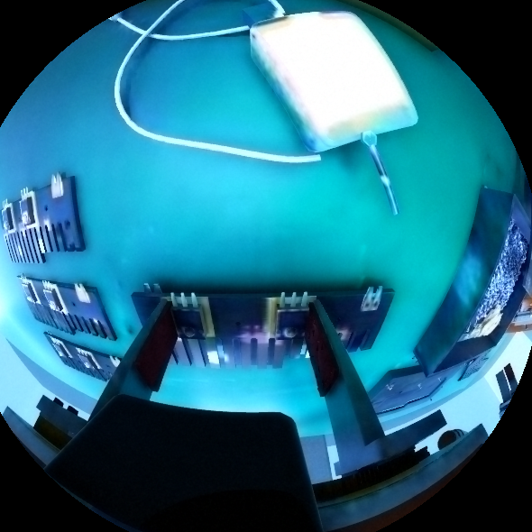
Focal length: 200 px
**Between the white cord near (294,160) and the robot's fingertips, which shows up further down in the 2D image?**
The robot's fingertips

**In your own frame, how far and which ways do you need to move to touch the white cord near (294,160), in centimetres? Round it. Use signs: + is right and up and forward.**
(2, 8, 1)

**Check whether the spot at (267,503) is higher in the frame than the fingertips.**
No

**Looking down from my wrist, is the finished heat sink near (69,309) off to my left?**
Yes

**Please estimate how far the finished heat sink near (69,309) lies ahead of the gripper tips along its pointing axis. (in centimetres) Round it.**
1

